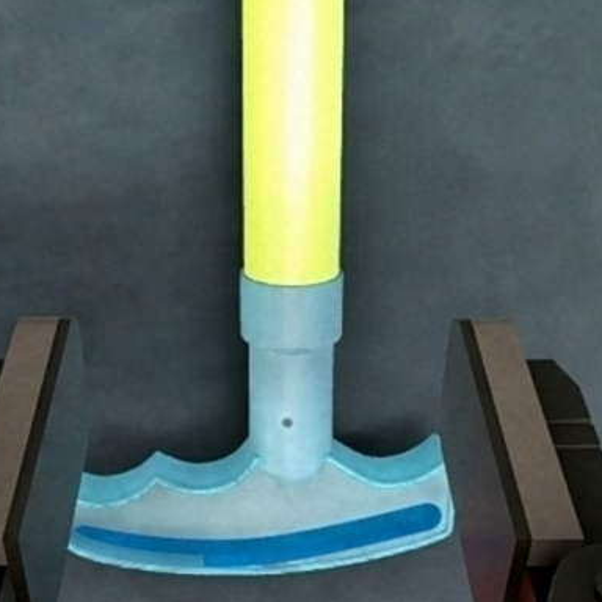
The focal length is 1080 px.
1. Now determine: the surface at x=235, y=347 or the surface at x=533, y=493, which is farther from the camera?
The surface at x=235, y=347.
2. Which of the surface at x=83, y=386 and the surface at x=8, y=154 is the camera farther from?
The surface at x=8, y=154.
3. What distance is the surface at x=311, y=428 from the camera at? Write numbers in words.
Twenty centimetres.
